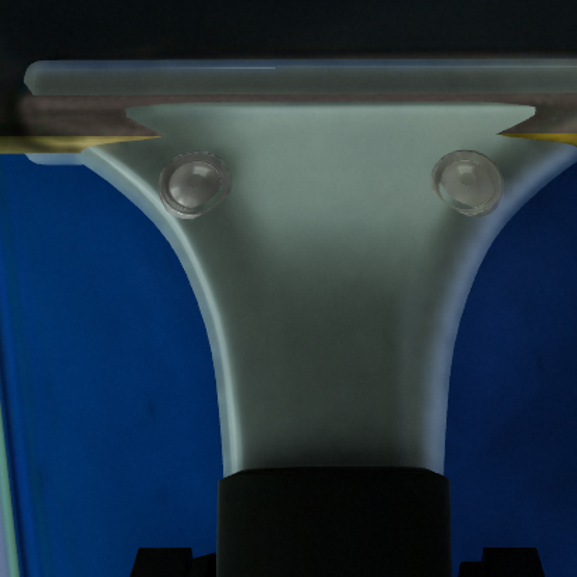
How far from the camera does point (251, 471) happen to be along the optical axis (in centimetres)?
8.1

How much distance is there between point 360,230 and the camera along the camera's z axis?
9.5 centimetres

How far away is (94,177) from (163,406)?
0.05 m

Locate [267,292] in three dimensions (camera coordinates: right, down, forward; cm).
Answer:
(-0.2, 0.0, 9.2)

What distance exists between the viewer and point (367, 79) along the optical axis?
0.362ft

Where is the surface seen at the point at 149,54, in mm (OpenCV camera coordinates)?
(-21, -36, 117)

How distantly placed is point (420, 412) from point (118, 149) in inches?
2.16

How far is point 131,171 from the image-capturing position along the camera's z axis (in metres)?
0.10

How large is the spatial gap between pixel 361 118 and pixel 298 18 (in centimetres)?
2.6

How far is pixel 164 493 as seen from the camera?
0.14 metres

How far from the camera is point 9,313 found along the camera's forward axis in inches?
5.72

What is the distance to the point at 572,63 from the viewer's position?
0.11 metres

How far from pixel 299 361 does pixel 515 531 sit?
0.07 metres

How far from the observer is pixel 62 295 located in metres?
0.15

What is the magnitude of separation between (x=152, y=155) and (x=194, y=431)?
0.06 m

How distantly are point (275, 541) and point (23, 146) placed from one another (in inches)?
2.60

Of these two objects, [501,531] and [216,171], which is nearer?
[216,171]

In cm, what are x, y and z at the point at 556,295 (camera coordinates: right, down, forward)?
(5.0, 0.1, 13.9)

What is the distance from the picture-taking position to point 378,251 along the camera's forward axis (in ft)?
0.31

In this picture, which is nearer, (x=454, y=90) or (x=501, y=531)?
(x=454, y=90)
